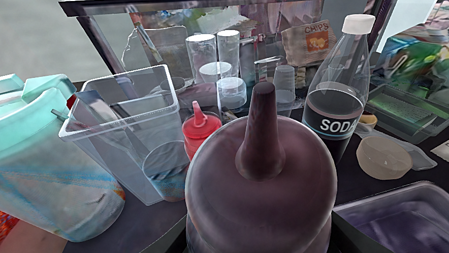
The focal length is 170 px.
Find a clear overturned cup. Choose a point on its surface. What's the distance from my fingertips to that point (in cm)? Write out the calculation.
Where the fingertips would meet: at (256, 208), depth ≈ 10.5 cm
Clear overturned cup: at (284, 80), depth ≈ 37.7 cm
Forward = object depth - fingertip depth = 37.7 - 10.5 = 27.2 cm
Right of the fingertips ≈ 8.3 cm
Down from the fingertips ≈ -13.7 cm
Straight-line distance = √(forward² + right² + down²) = √(27.2² + 8.3² + (-13.7)²) = 31.6 cm
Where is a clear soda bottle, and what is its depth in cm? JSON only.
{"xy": [346, 64], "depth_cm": 22.5}
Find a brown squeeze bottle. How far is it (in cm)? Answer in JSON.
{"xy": [250, 248], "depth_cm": 4.3}
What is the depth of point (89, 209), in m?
0.24
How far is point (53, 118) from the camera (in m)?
0.19
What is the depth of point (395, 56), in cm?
49.3
